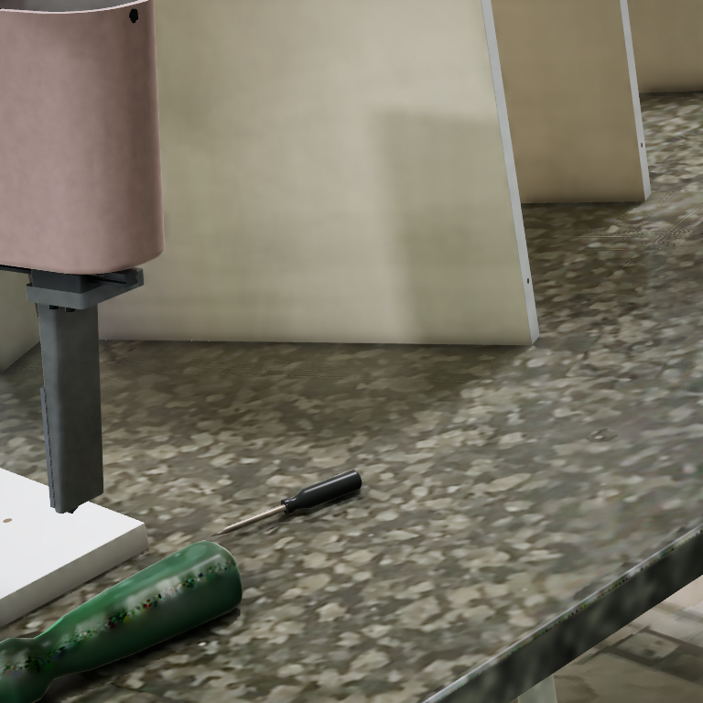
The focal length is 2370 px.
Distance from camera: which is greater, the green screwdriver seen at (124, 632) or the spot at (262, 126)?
the spot at (262, 126)

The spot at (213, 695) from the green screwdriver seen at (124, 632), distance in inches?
approximately 1.9 inches

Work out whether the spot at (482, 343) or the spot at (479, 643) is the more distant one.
the spot at (482, 343)

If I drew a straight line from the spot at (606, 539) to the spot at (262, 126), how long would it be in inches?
approximately 12.2 inches

